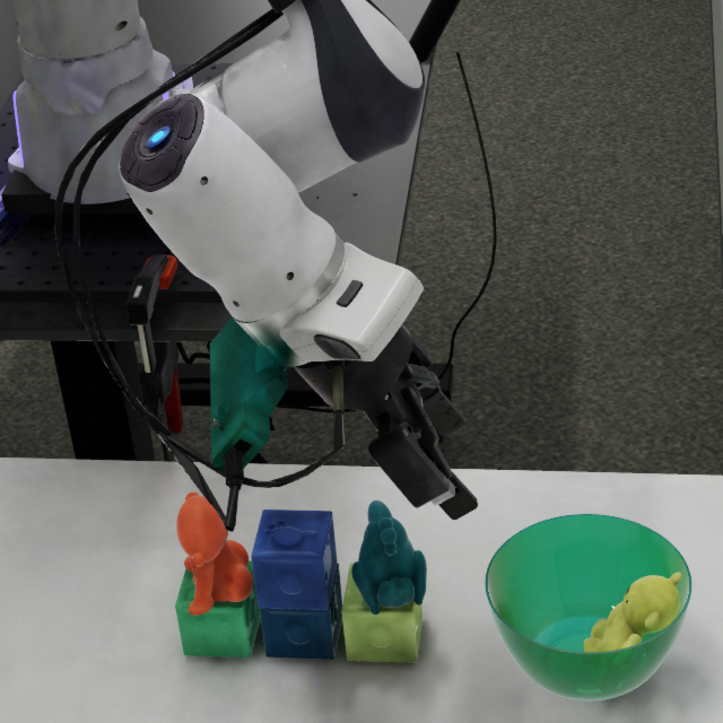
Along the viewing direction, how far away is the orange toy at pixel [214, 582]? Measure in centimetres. 138
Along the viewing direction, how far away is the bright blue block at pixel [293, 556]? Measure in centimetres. 134
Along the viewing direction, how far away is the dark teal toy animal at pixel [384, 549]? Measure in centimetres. 134
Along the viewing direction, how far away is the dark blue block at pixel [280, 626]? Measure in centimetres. 139
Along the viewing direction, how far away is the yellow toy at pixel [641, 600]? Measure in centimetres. 132
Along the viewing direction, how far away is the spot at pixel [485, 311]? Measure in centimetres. 290
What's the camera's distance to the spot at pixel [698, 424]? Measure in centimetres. 262
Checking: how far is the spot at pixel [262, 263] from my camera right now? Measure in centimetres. 113
